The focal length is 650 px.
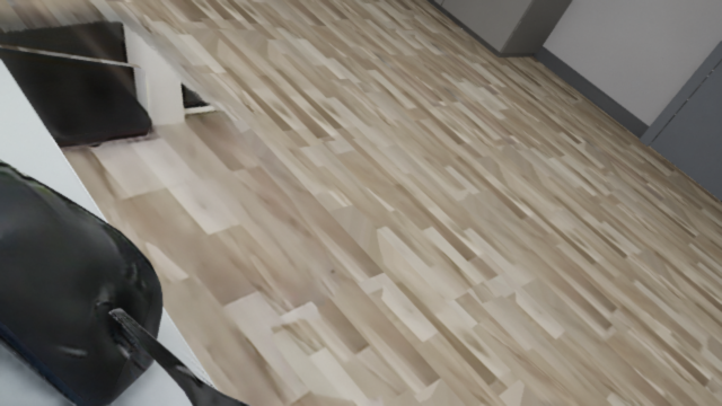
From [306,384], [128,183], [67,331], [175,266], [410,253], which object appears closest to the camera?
[67,331]

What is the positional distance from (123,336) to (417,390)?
110.7cm

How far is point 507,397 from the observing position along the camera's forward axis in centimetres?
151.4

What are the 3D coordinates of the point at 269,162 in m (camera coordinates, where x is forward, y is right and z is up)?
(1.811, -0.255, 0.111)

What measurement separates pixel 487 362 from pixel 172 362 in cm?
132.8

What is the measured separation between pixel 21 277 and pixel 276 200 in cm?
133.8

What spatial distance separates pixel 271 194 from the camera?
5.600ft

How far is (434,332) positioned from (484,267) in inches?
14.85

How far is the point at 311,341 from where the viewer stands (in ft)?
4.54

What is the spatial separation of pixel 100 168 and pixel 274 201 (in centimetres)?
42.7

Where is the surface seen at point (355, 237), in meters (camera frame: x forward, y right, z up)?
(1.727, -0.013, -0.091)

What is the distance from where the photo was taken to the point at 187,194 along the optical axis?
61.56 inches

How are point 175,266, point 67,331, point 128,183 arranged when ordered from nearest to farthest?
point 67,331, point 175,266, point 128,183

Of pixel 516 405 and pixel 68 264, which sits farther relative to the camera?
pixel 516 405

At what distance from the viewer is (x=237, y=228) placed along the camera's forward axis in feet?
5.08

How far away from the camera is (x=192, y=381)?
35.1 cm

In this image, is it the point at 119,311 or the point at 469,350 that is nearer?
the point at 119,311

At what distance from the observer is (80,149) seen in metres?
1.52

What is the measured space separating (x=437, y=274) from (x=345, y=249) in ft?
0.89

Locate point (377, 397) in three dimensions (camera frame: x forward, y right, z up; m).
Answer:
(1.344, 0.034, -0.401)

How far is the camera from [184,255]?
1.41m

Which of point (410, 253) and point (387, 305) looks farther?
point (410, 253)

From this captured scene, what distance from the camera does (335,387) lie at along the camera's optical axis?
131.7cm
